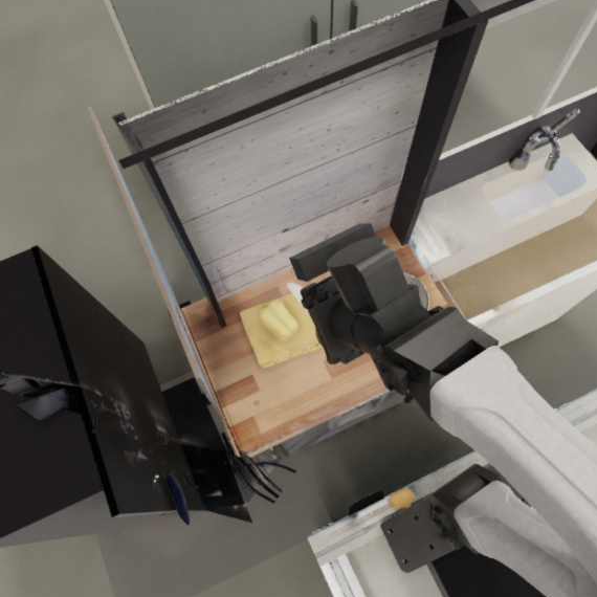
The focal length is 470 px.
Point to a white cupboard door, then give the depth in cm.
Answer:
(522,315), 95.2 cm

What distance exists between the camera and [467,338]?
1.240ft

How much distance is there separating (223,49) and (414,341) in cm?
91.1

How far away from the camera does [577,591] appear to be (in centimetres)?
33.8

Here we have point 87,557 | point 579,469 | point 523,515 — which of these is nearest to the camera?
point 579,469

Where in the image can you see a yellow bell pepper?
(278, 317)

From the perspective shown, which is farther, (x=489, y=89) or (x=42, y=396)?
(x=489, y=89)

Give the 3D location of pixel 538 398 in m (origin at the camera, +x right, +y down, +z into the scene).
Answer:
(0.168, 0.071, 0.331)

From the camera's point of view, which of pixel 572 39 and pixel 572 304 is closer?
pixel 572 304

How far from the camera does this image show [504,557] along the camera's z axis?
44.7cm

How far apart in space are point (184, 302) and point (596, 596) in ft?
3.875

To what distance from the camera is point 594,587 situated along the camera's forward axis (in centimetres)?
33.4

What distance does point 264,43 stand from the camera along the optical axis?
1087 mm

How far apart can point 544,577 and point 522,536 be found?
39 millimetres

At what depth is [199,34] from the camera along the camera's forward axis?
0.999 metres

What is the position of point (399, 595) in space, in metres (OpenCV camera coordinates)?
(0.142, 0.419, 0.639)

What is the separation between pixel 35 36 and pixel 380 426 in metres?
1.885

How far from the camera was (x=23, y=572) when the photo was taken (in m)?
1.082

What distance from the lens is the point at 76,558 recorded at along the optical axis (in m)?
1.091
